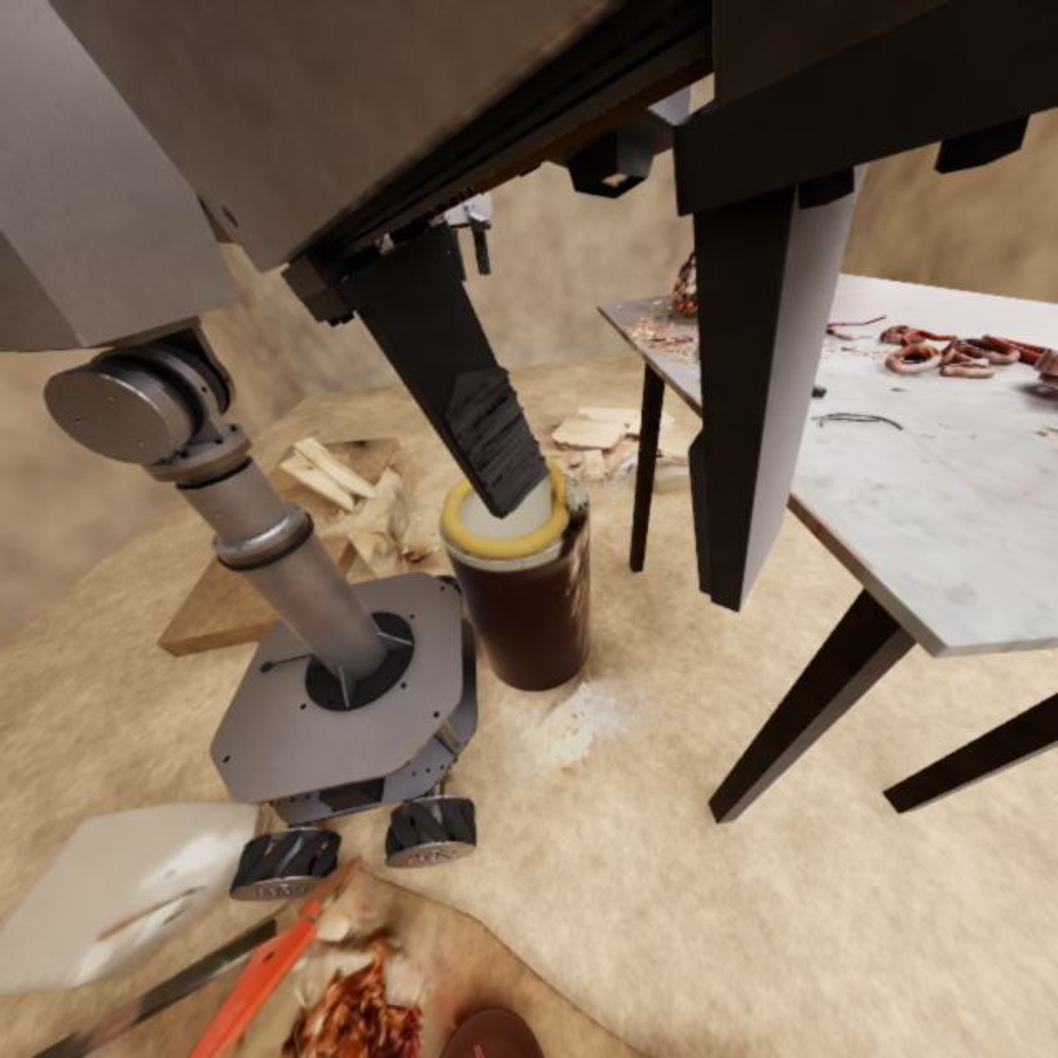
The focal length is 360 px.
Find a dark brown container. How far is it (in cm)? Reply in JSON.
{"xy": [543, 619], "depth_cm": 84.6}
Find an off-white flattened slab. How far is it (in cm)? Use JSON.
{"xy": [152, 878], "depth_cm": 74.7}
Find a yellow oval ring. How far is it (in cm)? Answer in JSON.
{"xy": [490, 546], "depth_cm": 69.6}
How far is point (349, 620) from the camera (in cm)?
72.0
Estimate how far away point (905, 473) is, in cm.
26.8
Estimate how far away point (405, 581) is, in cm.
103.5
